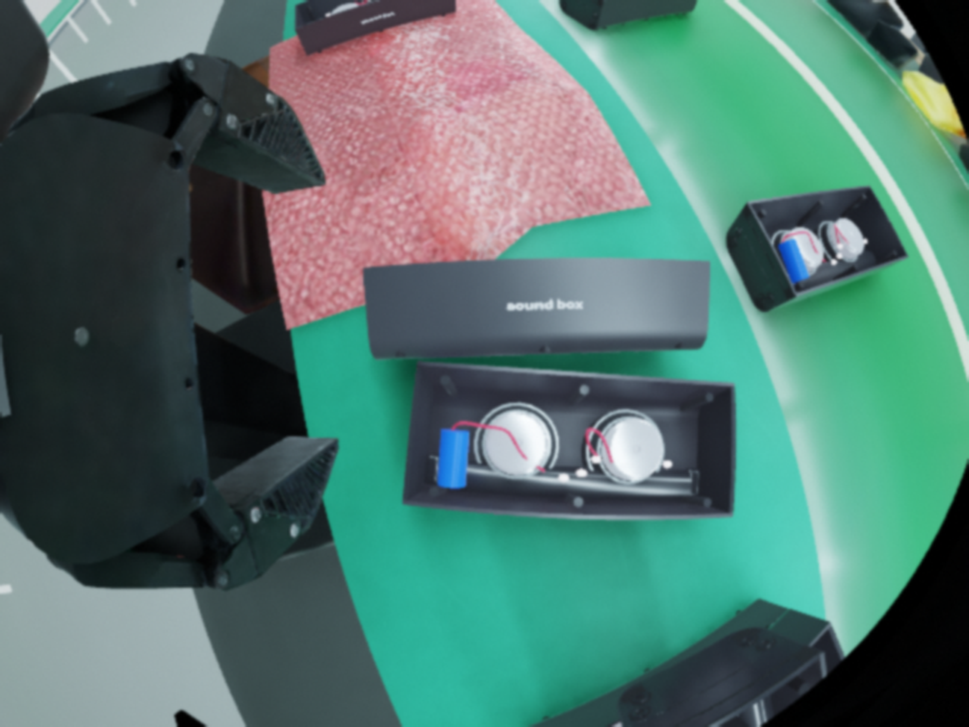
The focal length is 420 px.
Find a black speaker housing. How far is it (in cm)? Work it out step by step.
Pixel: (674, 309)
Edges: (536, 259), (539, 354)
Apparent size = sqrt((539 - 536)^2 + (354 - 259)^2) = 95 px
Actual size ≈ 5.9 cm
Depth = focal length * actual size / apparent size = 420 * 5.9 / 95 = 26.1 cm
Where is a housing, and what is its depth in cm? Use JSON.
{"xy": [841, 224], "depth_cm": 30.7}
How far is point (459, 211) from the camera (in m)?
0.35
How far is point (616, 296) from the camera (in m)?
0.24
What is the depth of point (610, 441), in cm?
26.9
